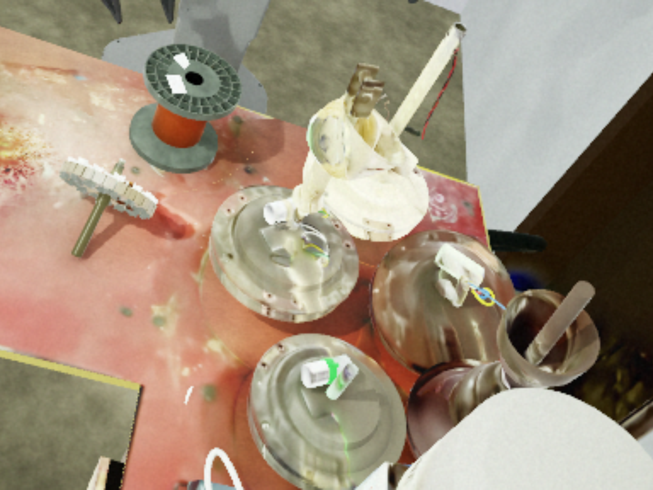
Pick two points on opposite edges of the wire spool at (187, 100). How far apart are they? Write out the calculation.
Physical size ≈ 19.7 cm
Edges: (170, 171), (201, 47)
Apparent size = √((201 − 170)² + (171 − 47)²) = 128 px
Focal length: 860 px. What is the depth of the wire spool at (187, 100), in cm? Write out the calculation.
Distance from the camera = focal length × physical size ÷ apparent size = 860 × 19.7 ÷ 128 = 132.4 cm
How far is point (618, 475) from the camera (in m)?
0.804
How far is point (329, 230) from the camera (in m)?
1.237
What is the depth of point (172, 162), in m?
1.318
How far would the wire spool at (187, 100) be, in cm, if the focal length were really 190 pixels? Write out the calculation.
Distance from the camera = focal length × physical size ÷ apparent size = 190 × 19.7 ÷ 128 = 29.2 cm
